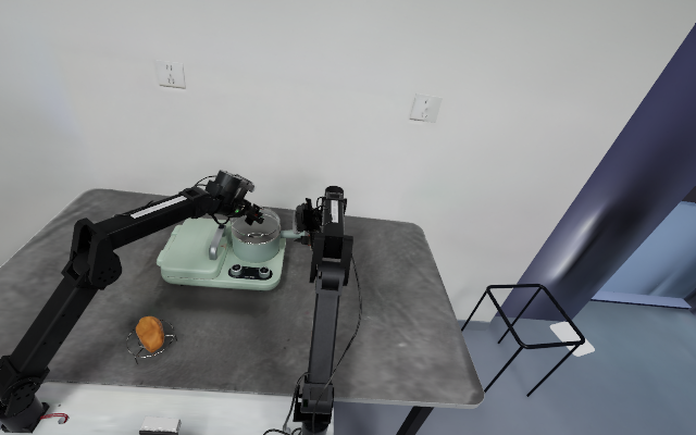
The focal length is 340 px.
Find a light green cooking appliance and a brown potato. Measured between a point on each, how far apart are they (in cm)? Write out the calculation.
Light green cooking appliance: at (203, 257), depth ~ 105.1 cm
Brown potato: at (146, 333), depth ~ 84.4 cm
Difference in the image plane ~ 17.3 cm
Depth difference = 105.1 - 84.4 = 20.7 cm
Straight-line distance = sqrt(difference in the image plane**2 + depth difference**2) = sqrt(17.3**2 + 20.7**2) = 27.0 cm
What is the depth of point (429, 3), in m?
1.024
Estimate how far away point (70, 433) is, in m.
0.719
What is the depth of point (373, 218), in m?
1.518
